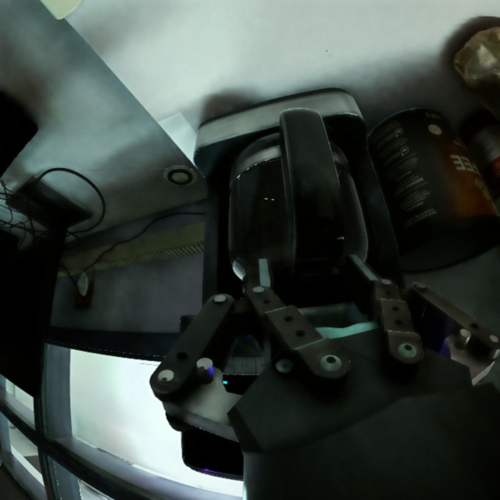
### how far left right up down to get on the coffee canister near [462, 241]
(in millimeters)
195 to the right, 2 up

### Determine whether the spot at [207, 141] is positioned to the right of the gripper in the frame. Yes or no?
no

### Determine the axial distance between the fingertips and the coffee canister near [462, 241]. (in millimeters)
57

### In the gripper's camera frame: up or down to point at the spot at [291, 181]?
up

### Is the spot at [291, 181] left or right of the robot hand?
left

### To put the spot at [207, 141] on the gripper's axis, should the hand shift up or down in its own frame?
up

